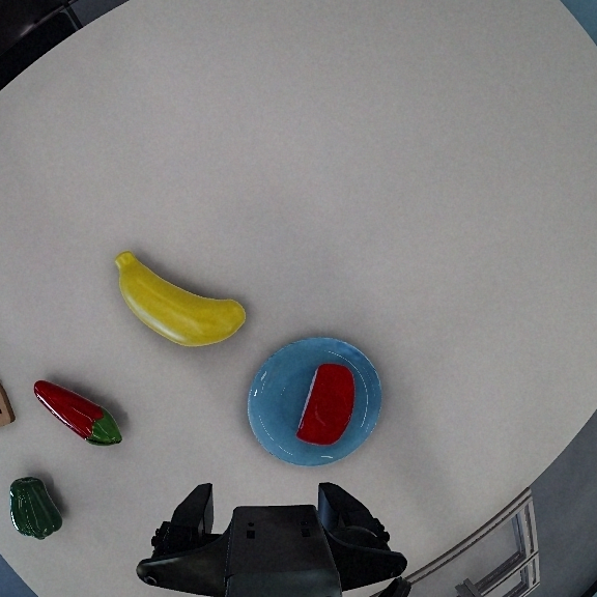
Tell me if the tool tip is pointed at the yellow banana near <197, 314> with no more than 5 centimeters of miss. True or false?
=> False
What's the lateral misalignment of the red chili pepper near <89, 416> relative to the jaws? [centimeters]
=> 12.0 centimeters left
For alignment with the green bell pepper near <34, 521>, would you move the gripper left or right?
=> Left
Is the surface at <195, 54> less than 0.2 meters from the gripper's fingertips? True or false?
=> False
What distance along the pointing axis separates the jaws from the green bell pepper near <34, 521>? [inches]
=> 1.4 inches
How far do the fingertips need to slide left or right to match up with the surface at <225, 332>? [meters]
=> 0.025 meters left
